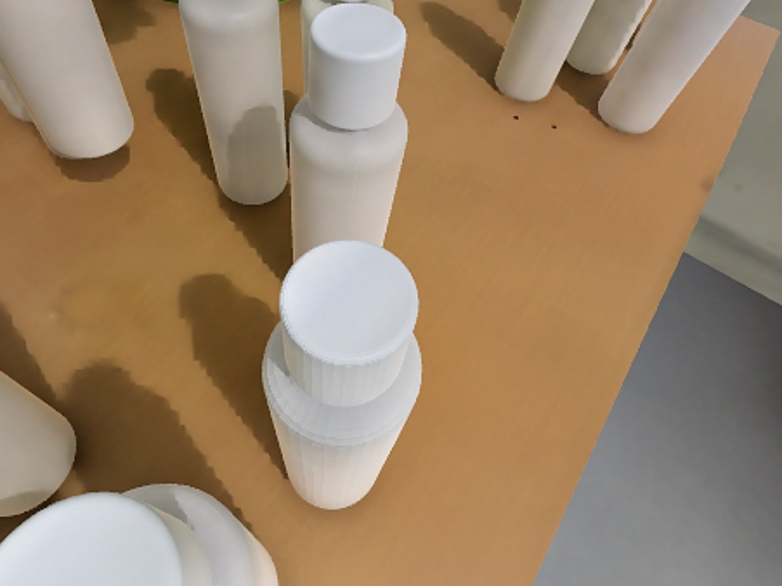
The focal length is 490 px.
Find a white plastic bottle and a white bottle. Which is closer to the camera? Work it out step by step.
White plastic bottle: pixel (28, 14), depth ~ 15.8 cm
White bottle: pixel (252, 118), depth ~ 21.1 cm
Depths: 15.8 < 21.1
Closer: white plastic bottle
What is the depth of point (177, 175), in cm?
26.7
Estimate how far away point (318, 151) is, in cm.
14.1
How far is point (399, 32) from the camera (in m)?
0.125
